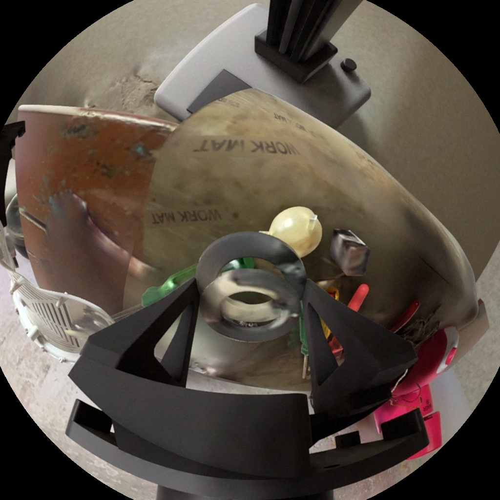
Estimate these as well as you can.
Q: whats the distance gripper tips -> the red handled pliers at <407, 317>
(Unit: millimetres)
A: 255 mm
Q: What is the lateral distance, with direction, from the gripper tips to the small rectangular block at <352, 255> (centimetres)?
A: right: 7.3 cm
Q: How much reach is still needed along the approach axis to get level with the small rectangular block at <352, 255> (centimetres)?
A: 1.8 cm
